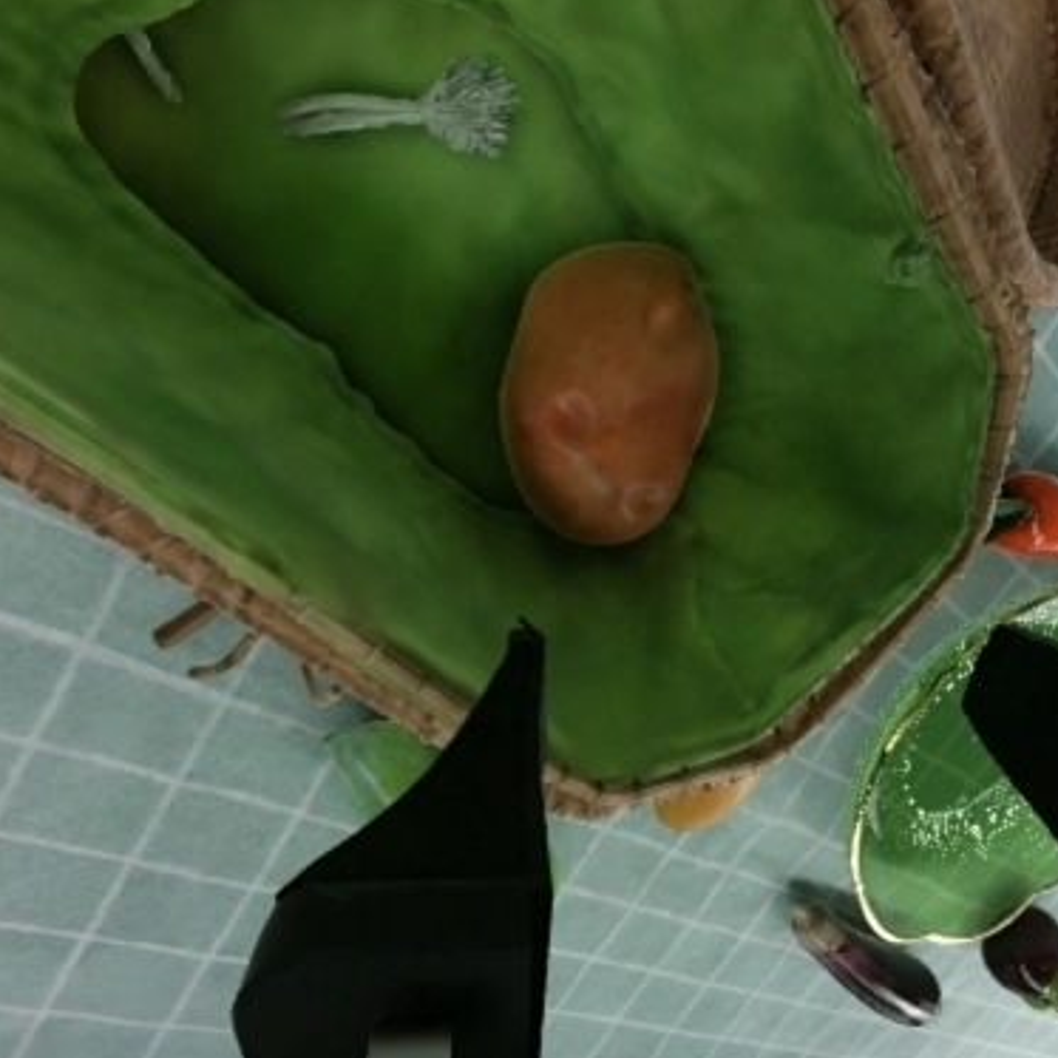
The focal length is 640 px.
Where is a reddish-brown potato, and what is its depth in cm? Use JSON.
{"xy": [616, 398], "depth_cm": 17.6}
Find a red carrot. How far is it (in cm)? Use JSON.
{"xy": [1050, 511], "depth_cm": 29.7}
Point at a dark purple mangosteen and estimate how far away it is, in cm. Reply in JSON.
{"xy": [1019, 945], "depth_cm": 45.5}
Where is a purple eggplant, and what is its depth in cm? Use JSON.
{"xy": [875, 985], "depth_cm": 39.5}
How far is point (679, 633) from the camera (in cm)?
20.0
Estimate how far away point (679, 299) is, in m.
0.177
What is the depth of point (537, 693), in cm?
9.1
